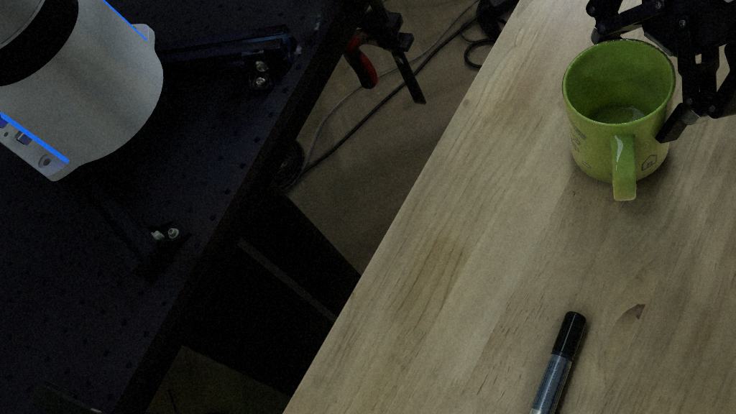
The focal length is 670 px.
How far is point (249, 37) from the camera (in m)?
0.682
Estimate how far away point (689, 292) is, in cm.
53.2
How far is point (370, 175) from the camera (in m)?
1.517
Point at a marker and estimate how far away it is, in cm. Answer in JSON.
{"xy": [557, 379], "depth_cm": 51.7}
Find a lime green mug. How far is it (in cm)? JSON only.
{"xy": [619, 107], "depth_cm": 61.8}
